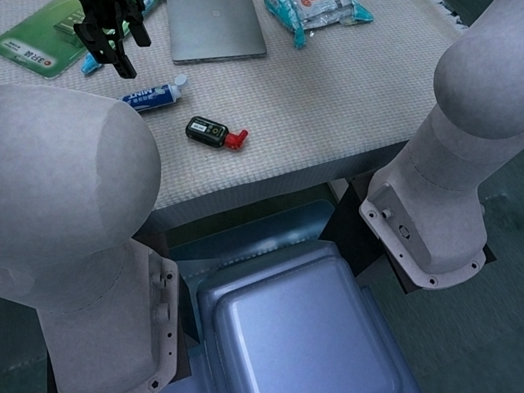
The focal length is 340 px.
open gripper how much for the small black bottle @ 212,139? Report lengths in centimeters.
5 cm
longest dimension the small black bottle @ 212,139
Report lengths in centimeters.
8 cm
What's the z-distance of the small black bottle @ 212,139 from the camera? Report lengths in centimeters.
62 cm
